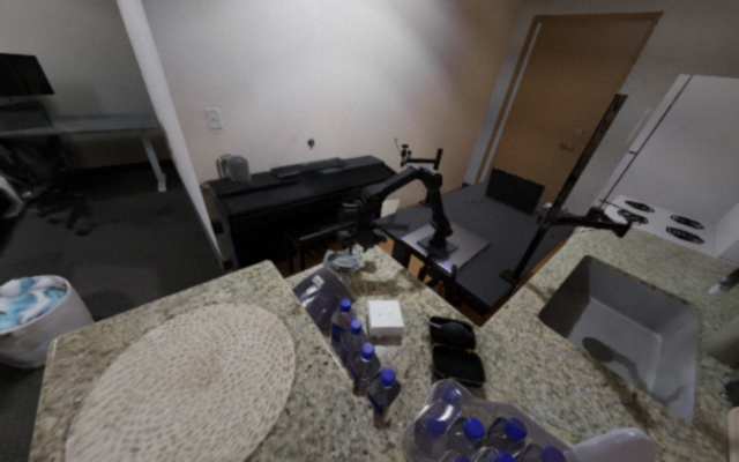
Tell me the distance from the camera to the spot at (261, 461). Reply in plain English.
Looks like 0.42 m.
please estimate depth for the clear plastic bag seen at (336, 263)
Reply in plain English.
Roughly 0.97 m.
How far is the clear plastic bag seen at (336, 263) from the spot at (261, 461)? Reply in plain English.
It's about 0.61 m.
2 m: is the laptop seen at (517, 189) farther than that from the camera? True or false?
False.
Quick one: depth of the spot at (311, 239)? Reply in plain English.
Around 1.74 m.
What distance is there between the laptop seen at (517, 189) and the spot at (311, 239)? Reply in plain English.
Looks like 1.39 m.
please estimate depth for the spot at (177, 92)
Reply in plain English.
1.35 m from the camera.
